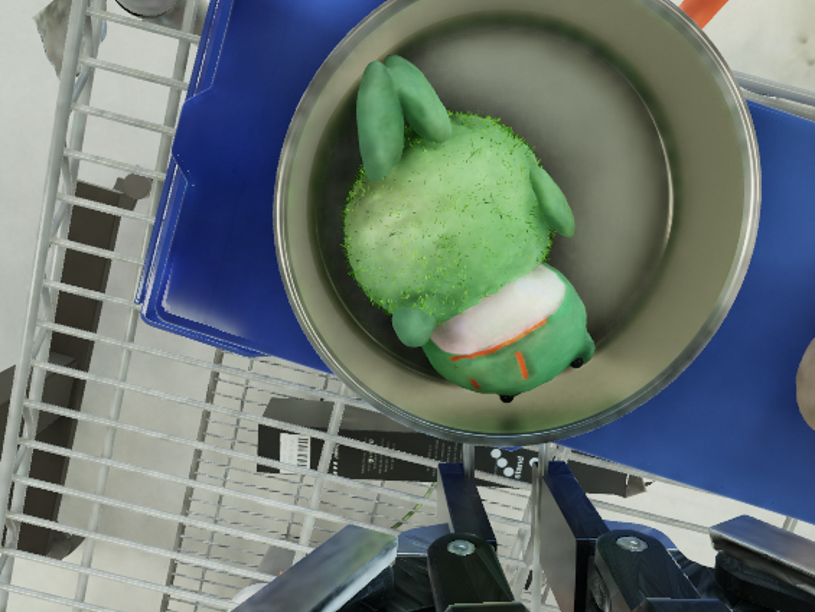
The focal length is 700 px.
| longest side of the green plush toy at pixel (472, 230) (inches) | 2.9 |
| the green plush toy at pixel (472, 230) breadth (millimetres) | 45 |
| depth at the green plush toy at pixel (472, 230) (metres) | 0.137 |
